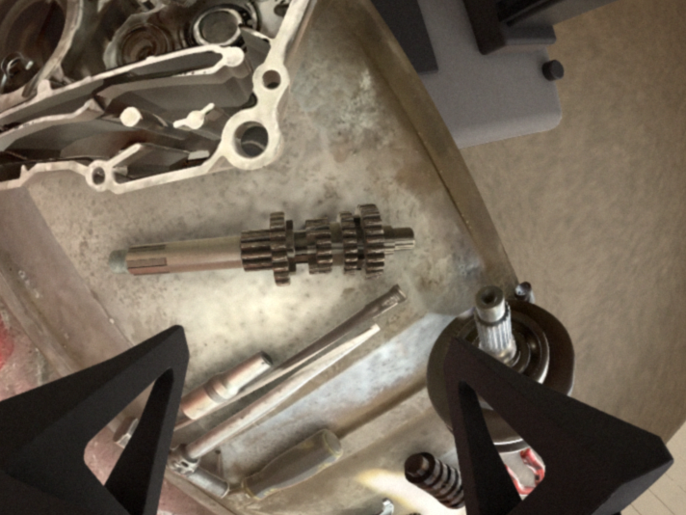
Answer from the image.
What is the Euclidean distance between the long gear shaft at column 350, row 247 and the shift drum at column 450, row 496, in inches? 11.8
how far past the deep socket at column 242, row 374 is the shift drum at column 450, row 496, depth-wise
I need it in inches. 2.4
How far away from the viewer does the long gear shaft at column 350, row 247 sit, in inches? 8.5
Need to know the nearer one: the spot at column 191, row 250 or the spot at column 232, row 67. spot at column 232, row 67
